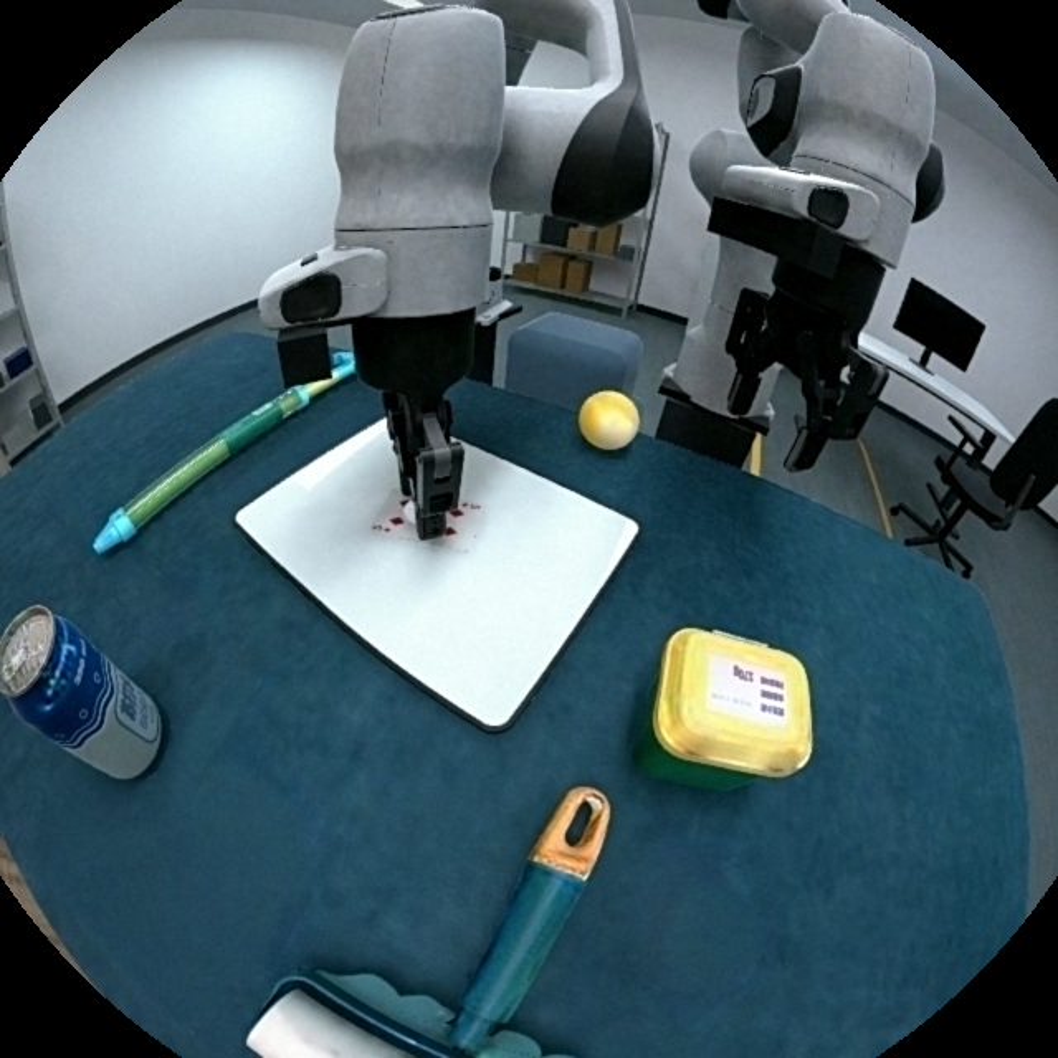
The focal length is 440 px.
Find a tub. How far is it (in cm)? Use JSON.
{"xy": [733, 723], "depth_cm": 17.4}
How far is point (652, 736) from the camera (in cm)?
19.6
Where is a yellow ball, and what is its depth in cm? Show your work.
Pixel: (614, 428)
Opposite edges: (588, 400), (629, 441)
Apparent span = sqrt((629 - 588)^2 + (441 - 400)^2) = 58 px
True span ≈ 5.9 cm
Depth = focal length * true span / apparent span = 440 * 5.9 / 58 = 44.8 cm
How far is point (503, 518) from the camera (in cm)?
35.9
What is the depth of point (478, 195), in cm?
17.1
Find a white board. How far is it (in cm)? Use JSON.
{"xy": [518, 599], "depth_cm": 30.2}
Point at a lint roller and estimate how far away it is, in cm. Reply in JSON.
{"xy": [549, 900], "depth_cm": 14.5}
